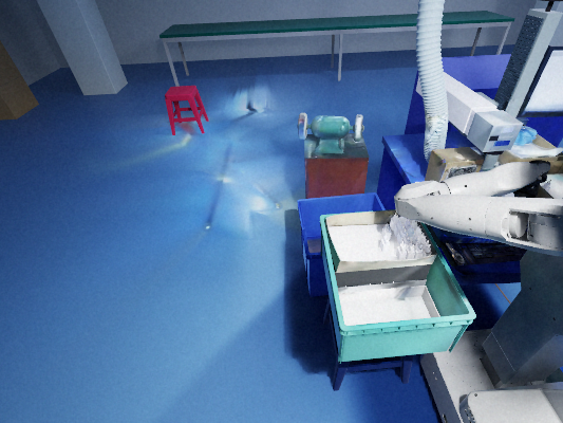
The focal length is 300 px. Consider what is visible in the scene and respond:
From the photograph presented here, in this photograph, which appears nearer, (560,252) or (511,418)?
(560,252)

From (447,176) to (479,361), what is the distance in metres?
0.810

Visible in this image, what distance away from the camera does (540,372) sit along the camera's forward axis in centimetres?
100.4

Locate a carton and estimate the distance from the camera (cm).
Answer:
(369, 276), 114.8 cm

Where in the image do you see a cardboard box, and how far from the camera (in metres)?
(383, 218), 1.271 metres

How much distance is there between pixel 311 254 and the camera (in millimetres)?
1559

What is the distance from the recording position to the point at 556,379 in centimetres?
114.0

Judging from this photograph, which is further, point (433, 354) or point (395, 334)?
point (433, 354)

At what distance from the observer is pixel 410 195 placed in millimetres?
968

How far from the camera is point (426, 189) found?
0.966 meters

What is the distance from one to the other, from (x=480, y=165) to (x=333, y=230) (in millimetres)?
683

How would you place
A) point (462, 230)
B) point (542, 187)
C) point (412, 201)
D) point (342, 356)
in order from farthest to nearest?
point (542, 187)
point (342, 356)
point (412, 201)
point (462, 230)

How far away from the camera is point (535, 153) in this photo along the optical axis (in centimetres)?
131.8

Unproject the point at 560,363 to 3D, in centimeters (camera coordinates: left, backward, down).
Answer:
(-97.0, -95.6, 52.3)

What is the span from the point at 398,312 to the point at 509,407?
0.450 meters

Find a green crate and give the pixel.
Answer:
[409, 334]

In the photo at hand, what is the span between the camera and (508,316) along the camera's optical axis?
99.4cm

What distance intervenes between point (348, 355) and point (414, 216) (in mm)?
533

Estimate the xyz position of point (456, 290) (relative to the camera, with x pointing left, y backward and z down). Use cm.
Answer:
(-59.2, -95.1, 26.2)

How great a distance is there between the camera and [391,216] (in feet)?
4.154
